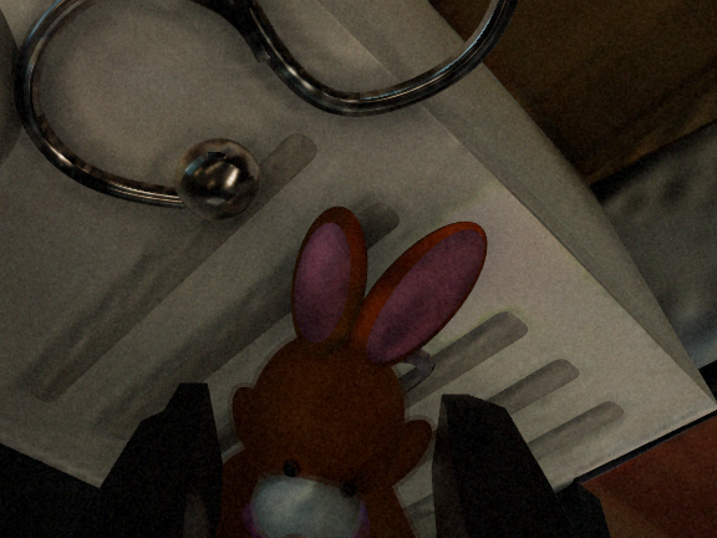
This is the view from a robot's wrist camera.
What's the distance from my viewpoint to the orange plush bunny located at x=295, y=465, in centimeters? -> around 10.0 cm
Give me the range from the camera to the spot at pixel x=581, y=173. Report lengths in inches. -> around 8.4 in
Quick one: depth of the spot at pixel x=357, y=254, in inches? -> around 3.8 in
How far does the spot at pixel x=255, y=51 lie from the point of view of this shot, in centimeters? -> around 8.6 cm
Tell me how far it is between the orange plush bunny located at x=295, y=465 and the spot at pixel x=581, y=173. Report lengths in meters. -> around 0.154 m
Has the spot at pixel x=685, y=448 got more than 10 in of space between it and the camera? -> no
